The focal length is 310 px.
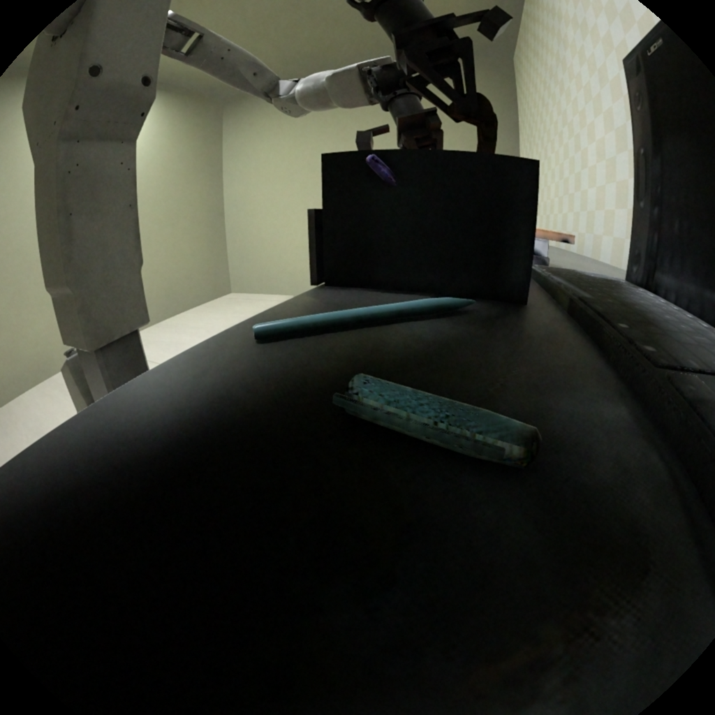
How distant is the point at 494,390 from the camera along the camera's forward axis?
0.097m

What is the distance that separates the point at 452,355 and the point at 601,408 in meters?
0.062

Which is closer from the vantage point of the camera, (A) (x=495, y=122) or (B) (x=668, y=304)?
(B) (x=668, y=304)

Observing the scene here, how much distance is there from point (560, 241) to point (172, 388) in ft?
1.352

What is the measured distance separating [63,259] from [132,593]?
582mm

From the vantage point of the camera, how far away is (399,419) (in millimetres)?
71

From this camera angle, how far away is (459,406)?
69mm

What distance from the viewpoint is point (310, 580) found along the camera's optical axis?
0.139ft

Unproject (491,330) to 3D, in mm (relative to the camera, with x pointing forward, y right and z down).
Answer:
(150, 68, -14)

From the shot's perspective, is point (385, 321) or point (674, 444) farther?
point (385, 321)

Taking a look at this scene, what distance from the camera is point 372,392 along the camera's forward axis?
7.7cm

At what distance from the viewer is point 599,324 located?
132 mm

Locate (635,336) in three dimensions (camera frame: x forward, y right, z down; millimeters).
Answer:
(108, 133, -10)

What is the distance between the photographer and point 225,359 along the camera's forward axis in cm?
12.1

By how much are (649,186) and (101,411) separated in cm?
49.4

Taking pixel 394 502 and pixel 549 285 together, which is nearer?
pixel 394 502

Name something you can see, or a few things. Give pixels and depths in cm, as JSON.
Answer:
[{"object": "box", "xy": [420, 224], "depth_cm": 20.0}, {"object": "light blue pen cap", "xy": [461, 422], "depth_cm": 6.6}]

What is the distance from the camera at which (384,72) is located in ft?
1.226
